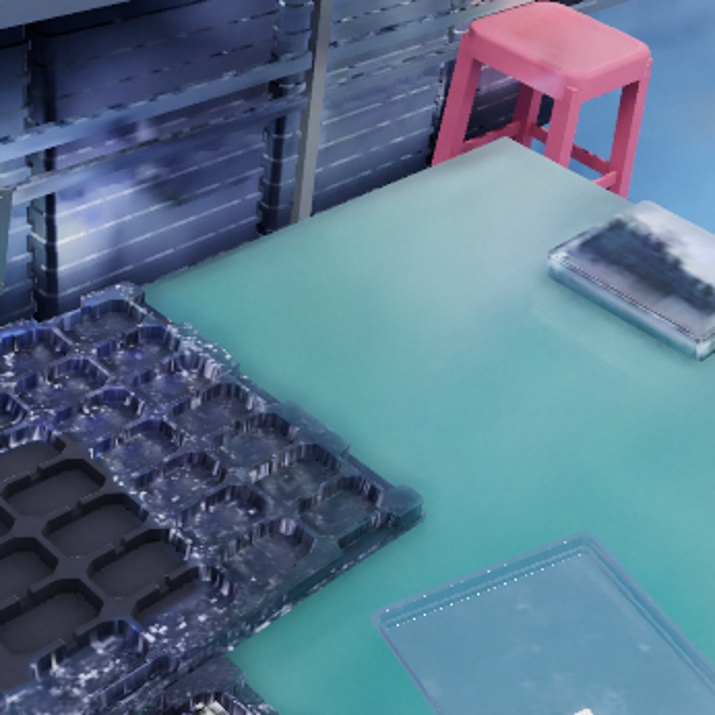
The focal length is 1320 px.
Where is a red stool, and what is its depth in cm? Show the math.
Pixel: (513, 46)
Edges: (452, 75), (642, 110)
Span in pixels = sqrt((642 - 452)^2 + (110 - 75)^2) = 193 px
Real span ≈ 44.2 cm
Distance = focal length * real span / span in pixels = 1320 * 44.2 / 193 = 302.3 cm
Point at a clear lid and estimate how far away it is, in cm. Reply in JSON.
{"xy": [538, 666], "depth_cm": 100.8}
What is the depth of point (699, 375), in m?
1.374
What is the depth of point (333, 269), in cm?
140.9
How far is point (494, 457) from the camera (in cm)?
120.5
